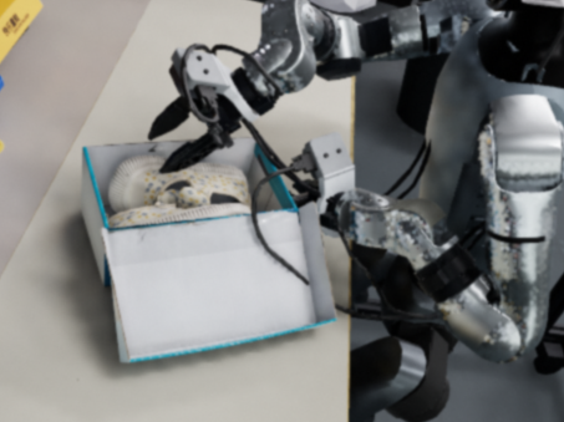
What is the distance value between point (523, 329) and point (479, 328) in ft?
0.14

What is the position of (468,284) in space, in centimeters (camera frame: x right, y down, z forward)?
(19.7, 7.7, 72.6)

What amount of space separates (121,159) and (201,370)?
281 millimetres

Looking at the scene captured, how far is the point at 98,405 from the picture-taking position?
67.5 centimetres

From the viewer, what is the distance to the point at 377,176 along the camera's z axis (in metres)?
2.42

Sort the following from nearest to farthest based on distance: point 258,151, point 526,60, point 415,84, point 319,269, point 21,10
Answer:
point 526,60, point 319,269, point 258,151, point 21,10, point 415,84

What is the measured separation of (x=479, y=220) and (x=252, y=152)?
307mm

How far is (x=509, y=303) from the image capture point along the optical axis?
0.70 m

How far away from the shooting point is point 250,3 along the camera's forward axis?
1431 mm

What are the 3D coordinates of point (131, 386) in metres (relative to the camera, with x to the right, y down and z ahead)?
(-0.154, 0.179, 0.698)

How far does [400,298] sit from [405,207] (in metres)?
0.25

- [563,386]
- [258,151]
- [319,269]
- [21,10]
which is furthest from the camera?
[563,386]

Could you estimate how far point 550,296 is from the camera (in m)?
1.77

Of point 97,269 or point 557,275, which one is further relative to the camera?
point 557,275

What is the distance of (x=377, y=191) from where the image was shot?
2.36 meters

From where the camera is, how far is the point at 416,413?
92.0 cm

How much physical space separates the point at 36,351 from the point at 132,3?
82.1cm

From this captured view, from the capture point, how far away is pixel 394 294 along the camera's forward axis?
0.98 meters

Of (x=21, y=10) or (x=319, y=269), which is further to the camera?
(x=21, y=10)

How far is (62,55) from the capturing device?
44.52 inches

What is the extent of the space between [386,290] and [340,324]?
20.4cm

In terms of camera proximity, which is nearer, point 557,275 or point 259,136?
point 259,136

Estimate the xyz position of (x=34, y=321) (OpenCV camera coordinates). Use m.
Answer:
(-0.264, 0.118, 0.731)
